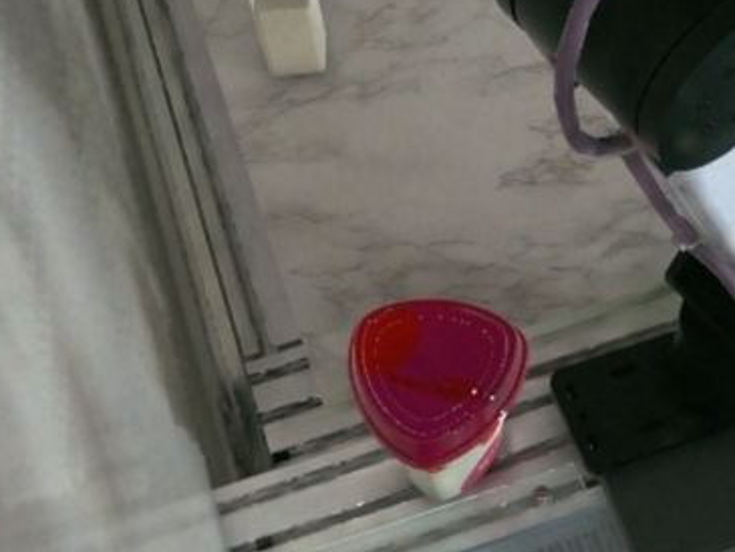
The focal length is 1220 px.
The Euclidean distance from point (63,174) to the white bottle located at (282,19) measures 323 millimeters.
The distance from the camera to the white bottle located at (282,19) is 874 millimeters.
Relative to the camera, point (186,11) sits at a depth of 1000 millimeters.
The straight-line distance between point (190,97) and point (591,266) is 353 millimeters.
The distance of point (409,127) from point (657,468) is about 318 millimeters.
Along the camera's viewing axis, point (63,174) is 591 millimeters out.
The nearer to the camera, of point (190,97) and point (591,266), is point (591,266).
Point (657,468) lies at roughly 695 millimeters from the camera.
